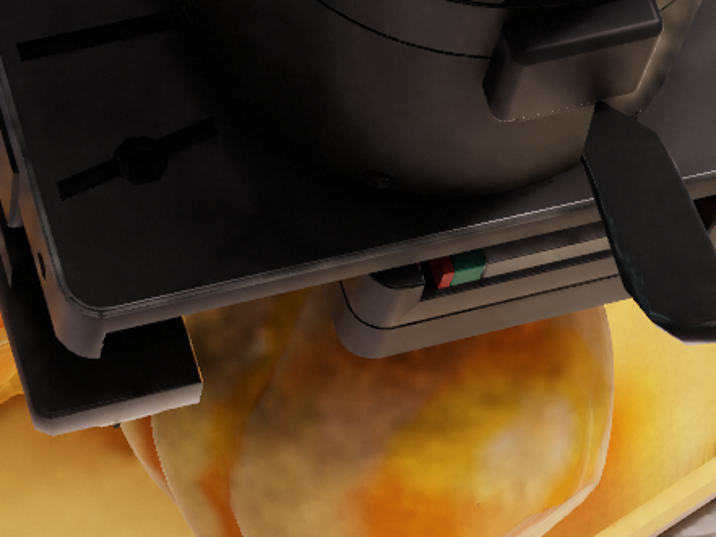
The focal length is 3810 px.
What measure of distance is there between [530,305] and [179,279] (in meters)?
0.05

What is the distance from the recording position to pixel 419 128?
39.6cm

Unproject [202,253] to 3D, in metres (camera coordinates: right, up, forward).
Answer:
(-0.017, 0.002, 0.405)

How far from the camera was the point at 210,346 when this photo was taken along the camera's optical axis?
1.558 ft

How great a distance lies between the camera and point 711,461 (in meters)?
0.63

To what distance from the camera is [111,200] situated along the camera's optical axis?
40.6cm

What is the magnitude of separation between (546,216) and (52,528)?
0.26 m

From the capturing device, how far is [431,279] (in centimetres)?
42.0

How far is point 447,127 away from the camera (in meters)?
0.40

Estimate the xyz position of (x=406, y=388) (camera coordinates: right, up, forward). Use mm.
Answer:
(6, -15, 461)

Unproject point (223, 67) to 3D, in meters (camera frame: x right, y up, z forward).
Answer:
(-0.014, 0.022, 0.410)

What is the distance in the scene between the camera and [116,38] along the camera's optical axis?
41.6 cm

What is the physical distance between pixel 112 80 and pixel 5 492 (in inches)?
10.32

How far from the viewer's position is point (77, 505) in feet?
2.16

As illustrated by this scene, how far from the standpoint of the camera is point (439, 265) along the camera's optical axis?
1.369ft
